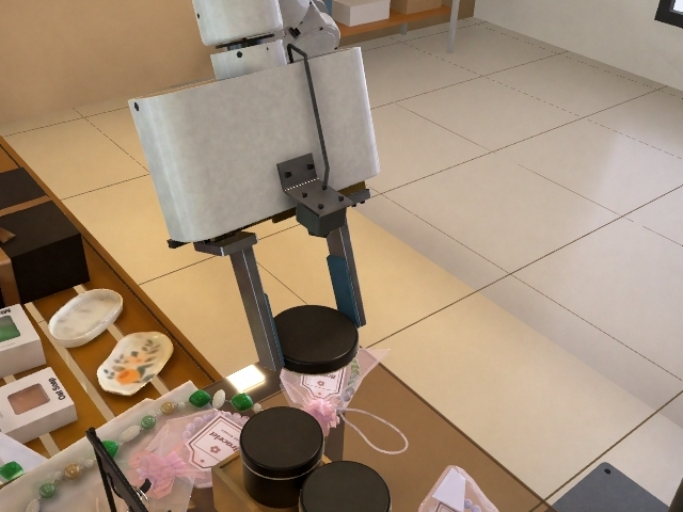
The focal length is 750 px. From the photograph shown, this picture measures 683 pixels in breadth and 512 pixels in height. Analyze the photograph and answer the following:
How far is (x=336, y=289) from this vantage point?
21.48 inches

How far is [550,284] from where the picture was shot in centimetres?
235.7

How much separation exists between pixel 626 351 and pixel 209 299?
1.206 m

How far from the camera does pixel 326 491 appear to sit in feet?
1.778

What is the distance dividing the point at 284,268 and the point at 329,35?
1715mm

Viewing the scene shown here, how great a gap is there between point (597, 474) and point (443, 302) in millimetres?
938

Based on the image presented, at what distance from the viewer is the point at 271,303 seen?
2.221m

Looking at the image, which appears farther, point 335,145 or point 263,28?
point 335,145

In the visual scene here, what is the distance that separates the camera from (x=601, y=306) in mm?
2272

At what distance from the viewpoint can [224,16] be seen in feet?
1.447

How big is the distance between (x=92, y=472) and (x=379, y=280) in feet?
5.626

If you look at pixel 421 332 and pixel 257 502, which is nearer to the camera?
pixel 257 502

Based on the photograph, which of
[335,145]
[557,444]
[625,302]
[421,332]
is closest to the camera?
[335,145]

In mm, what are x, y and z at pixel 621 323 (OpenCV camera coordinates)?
(824, 199, 2208)

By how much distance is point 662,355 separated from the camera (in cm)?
209.7

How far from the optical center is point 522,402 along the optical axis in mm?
1924

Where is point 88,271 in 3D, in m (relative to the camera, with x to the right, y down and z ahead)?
(-0.467, 0.029, 1.383)
